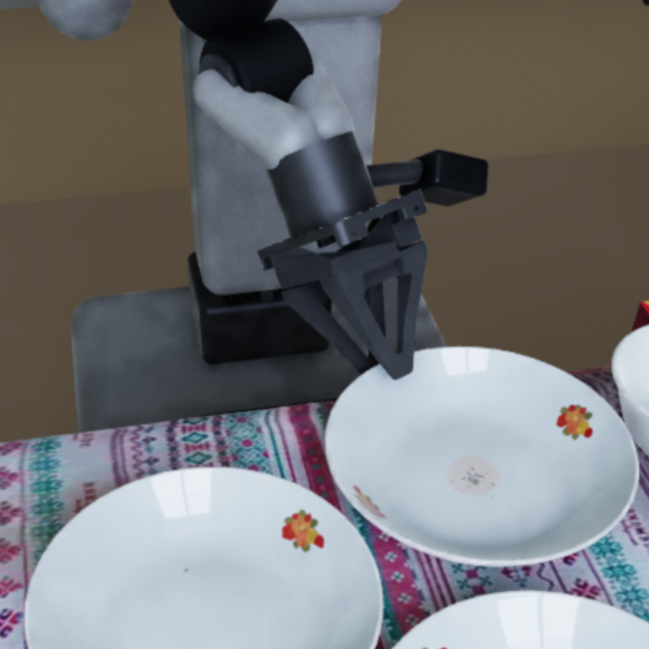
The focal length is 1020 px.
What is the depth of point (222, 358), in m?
1.233
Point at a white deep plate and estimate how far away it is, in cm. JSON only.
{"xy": [430, 441], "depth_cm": 62.6}
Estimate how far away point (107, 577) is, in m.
0.546
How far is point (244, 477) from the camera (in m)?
0.568
